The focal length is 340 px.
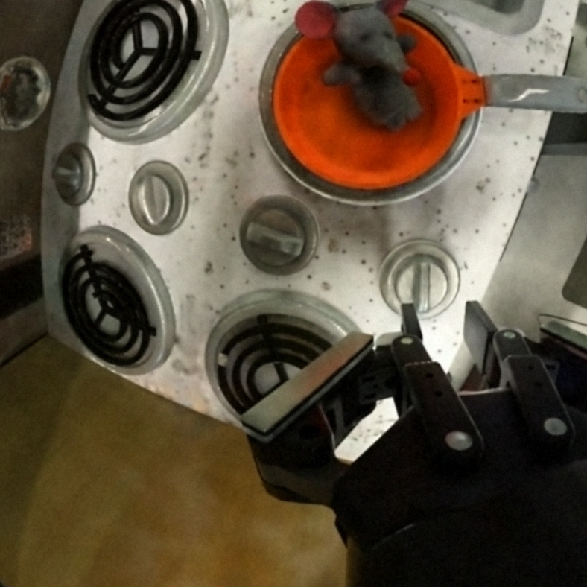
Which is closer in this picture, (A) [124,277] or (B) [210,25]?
(B) [210,25]

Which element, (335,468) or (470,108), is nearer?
(335,468)

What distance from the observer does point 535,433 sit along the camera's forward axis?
0.061m

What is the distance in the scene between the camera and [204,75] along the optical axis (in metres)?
0.181

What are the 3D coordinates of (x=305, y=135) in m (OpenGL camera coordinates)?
(0.004, 0.082, -0.166)

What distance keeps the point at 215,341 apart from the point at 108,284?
0.098m

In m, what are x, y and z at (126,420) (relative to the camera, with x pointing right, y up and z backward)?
(-0.150, -0.109, -0.263)

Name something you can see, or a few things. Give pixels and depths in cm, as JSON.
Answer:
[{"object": "grey mouse toy", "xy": [373, 59], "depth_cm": 11.5}, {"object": "hob knob", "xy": [419, 275], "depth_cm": 18.7}]

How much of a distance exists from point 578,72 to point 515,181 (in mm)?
762

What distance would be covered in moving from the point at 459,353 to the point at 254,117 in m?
0.824

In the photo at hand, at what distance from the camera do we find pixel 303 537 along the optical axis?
0.670 ft

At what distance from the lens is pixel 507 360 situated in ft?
0.301

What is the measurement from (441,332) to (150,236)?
0.725ft

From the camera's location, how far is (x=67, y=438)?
224 mm

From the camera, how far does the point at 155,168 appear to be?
21.5cm

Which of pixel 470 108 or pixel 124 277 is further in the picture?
pixel 124 277

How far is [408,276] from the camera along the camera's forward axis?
19.6cm

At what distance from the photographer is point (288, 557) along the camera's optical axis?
0.187 meters
